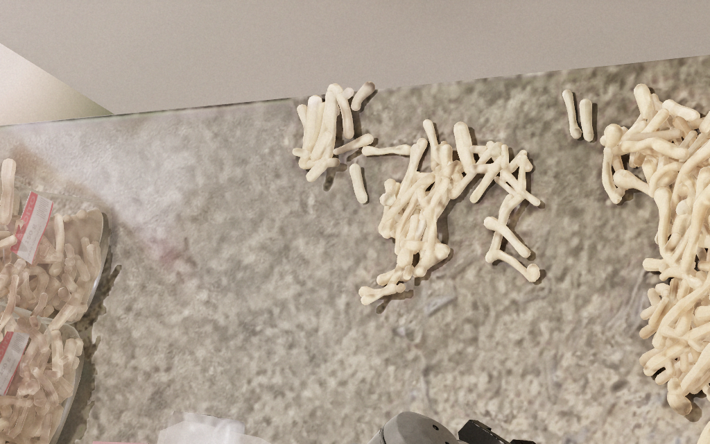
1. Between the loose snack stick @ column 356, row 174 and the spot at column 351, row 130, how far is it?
0.06 m
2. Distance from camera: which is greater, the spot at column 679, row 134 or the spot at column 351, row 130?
the spot at column 351, row 130
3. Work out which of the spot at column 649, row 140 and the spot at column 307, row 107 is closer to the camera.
the spot at column 649, row 140
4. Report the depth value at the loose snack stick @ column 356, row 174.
2.34 m
